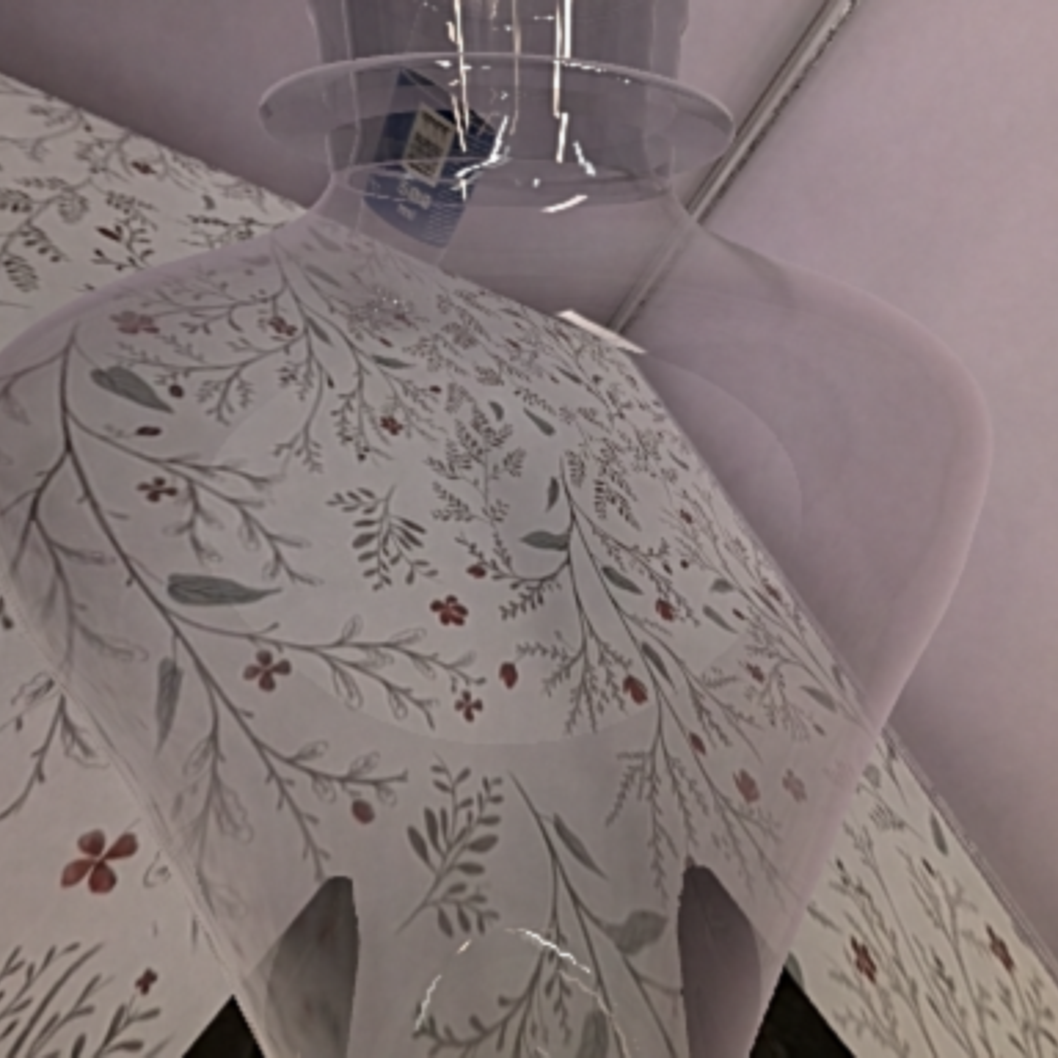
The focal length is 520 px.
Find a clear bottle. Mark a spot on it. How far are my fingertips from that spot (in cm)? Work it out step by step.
Where the fingertips would meet: pixel (520, 910), depth: about 8.4 cm
Clear bottle: pixel (304, 494), depth: about 6.5 cm
Ahead = object depth - fingertip depth = 6.5 - 8.4 = -1.9 cm
Right of the fingertips: about -2.6 cm
Down from the fingertips: about -6.5 cm
Straight-line distance = sqrt(ahead^2 + right^2 + down^2) = sqrt((-1.9)^2 + (-2.6)^2 + (-6.5)^2) = 7.3 cm
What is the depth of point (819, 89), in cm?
50.2
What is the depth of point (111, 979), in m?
0.12
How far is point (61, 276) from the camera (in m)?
0.25
